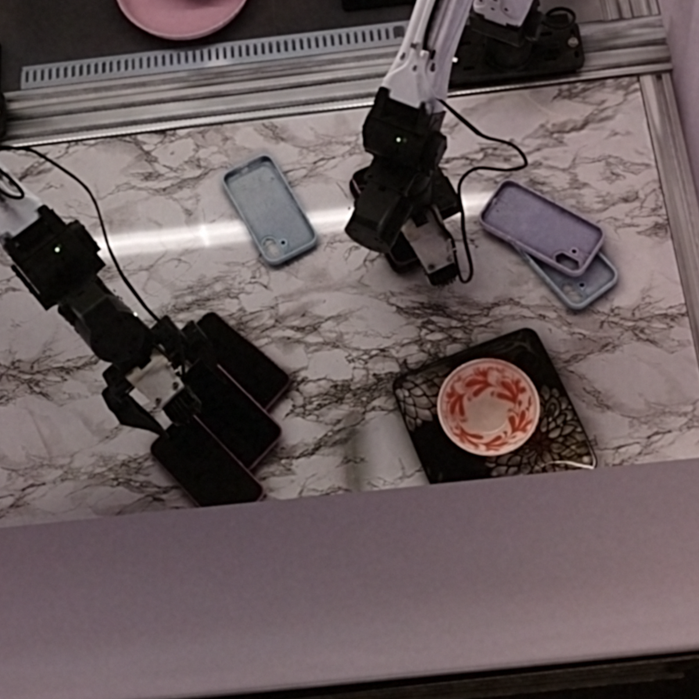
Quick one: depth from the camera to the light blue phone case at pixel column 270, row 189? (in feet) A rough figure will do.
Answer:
5
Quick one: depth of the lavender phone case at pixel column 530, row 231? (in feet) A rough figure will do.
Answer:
5
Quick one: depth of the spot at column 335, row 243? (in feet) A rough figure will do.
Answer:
5
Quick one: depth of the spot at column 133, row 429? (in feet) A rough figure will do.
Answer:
5
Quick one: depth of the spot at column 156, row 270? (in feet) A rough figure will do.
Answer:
5
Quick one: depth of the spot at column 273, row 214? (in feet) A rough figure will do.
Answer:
5
